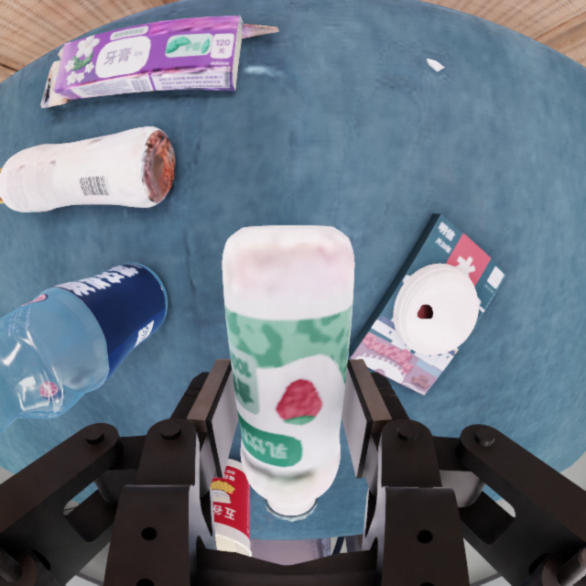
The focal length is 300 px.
the purple box located at column 78, row 76 distance from viewpoint (cm): 17.0
camera range to the spot at column 484, row 410 (cm): 29.8
camera-to-spot at column 103, row 292 distance (cm): 16.7
closer to viewer the blue bottle located at column 92, row 340 vs the white bottle located at column 146, row 166: blue bottle
depth at the spot at column 318, row 60 (cm): 20.5
the spot at column 198, row 381 z-depth (cm): 9.1
